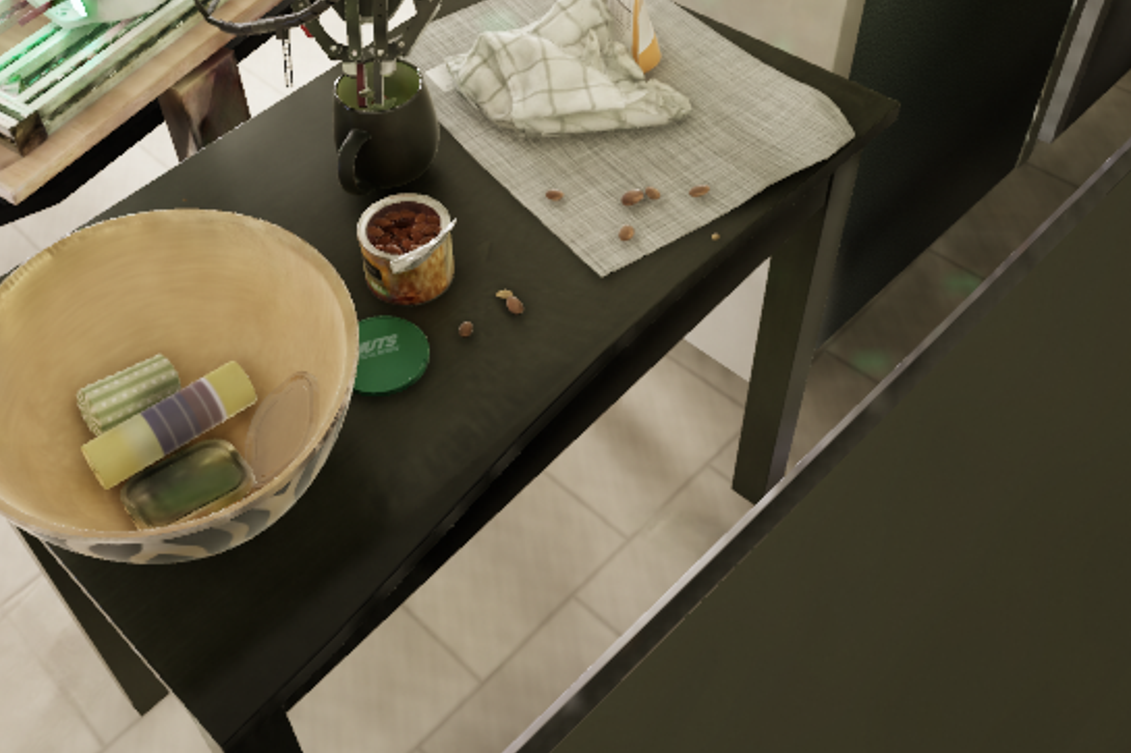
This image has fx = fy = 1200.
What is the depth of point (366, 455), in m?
1.004
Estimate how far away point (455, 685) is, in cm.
163.7
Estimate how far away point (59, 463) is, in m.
0.965
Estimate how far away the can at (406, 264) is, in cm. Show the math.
True size ≈ 10.6 cm
Opposite edges: (406, 193), (406, 306)
Size in pixels = 306 - 193 = 113 px
Distance = focal length * true size / size in pixels = 1200 * 10.6 / 113 = 112.6 cm
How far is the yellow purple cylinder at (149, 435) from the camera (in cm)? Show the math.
True size ≈ 14.3 cm
Opposite edges: (91, 469), (248, 379)
Size in pixels = sqrt((248 - 91)^2 + (469 - 379)^2) = 181 px
Distance = focal length * true size / size in pixels = 1200 * 14.3 / 181 = 94.8 cm
